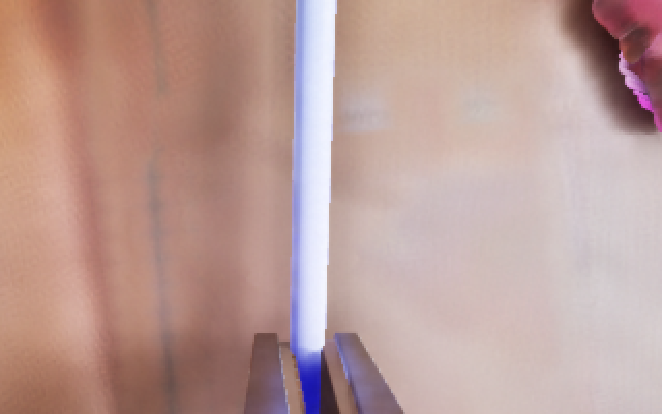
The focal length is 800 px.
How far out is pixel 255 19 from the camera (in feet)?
0.495

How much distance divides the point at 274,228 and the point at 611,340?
0.246ft

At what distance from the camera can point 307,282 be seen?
0.144 meters

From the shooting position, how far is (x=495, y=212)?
6.54 inches

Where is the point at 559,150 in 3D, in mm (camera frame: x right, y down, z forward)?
(45, -11, 165)

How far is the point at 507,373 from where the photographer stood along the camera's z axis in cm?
17.5

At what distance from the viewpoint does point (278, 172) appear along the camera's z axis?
0.520 ft

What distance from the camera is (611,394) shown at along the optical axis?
0.587 feet

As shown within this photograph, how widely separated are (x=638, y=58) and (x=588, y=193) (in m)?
0.028

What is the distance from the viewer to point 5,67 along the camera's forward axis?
147 mm

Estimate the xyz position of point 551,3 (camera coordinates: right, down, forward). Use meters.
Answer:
(0.041, -0.039, 0.157)

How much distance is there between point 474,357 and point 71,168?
0.092m

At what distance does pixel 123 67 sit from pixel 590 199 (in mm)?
97

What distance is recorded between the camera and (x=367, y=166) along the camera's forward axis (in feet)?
0.526

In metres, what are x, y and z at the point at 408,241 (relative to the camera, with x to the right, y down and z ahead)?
(0.015, 0.007, 0.165)

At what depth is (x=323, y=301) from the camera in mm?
147

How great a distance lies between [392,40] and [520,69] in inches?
1.01

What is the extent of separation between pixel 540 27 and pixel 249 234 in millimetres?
69
